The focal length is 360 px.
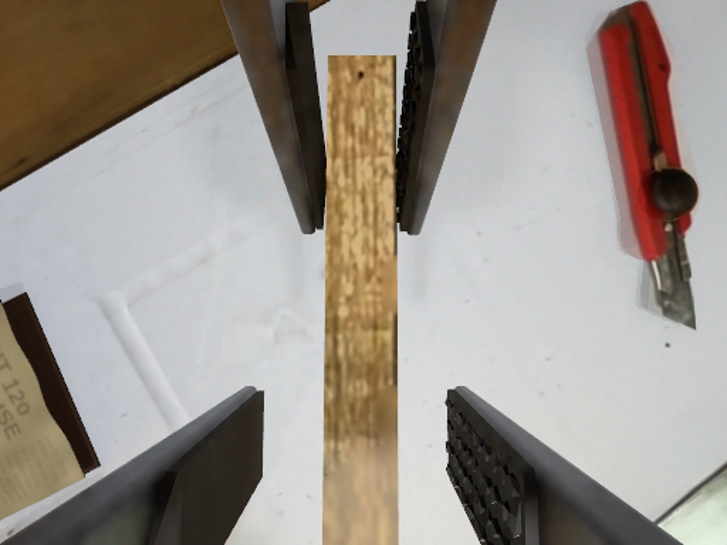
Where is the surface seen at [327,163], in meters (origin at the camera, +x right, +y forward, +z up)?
(-0.011, 0.111, 0.034)

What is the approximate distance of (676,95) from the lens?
0.189 metres

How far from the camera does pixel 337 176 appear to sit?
0.111m

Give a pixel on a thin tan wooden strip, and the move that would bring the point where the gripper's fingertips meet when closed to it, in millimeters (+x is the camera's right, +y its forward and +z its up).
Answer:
(371, 271), offset (5, 6, 46)

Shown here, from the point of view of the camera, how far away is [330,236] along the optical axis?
0.109m

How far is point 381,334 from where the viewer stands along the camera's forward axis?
0.107 meters

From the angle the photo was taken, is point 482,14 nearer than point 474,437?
Yes

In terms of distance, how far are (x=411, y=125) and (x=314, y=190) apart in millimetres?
29

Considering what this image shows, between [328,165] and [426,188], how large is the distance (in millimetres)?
38

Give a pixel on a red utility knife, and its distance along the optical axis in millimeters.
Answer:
(638, 95), 189 millimeters

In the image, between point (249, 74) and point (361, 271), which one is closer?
point (249, 74)

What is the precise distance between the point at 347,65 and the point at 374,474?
0.413 ft

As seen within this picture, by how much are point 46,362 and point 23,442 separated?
3.9 centimetres

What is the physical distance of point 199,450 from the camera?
0.062 metres

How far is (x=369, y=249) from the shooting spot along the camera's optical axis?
0.358 feet

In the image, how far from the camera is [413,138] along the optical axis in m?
0.076

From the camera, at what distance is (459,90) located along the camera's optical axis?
6.5cm

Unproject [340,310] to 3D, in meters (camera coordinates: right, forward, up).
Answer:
(-0.007, 0.108, -0.011)

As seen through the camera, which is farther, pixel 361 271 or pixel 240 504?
pixel 361 271
